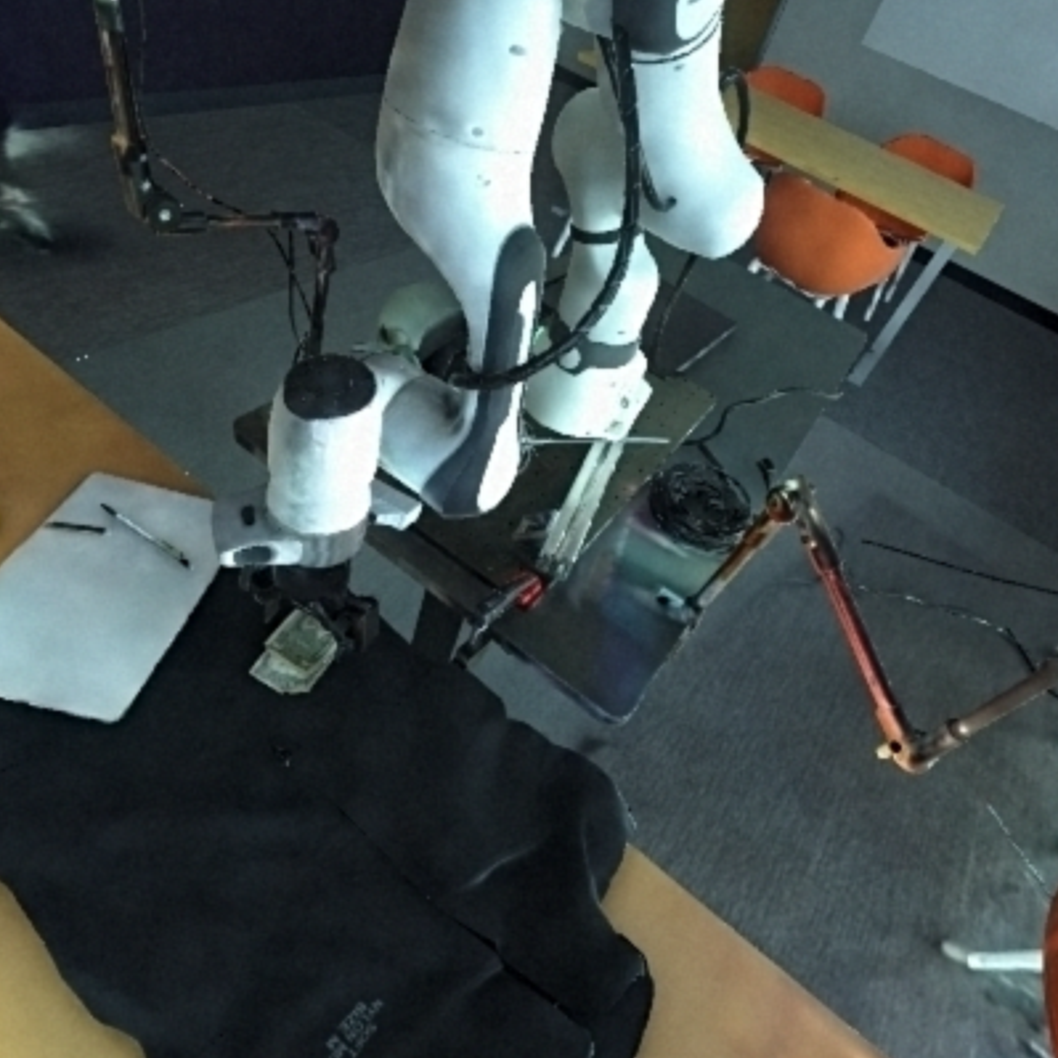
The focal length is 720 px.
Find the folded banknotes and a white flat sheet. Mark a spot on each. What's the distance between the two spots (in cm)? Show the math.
Folded banknotes: at (293, 653), depth ≈ 77.8 cm
White flat sheet: at (99, 645), depth ≈ 73.3 cm
Difference in the image plane ≈ 18.2 cm
Depth difference = 77.8 - 73.3 = 4.5 cm
Straight-line distance = √(difference in the image plane² + depth difference²) = √(18.2² + 4.5²) = 18.7 cm
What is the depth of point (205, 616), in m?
0.796
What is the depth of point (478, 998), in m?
0.610
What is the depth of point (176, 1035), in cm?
52.6
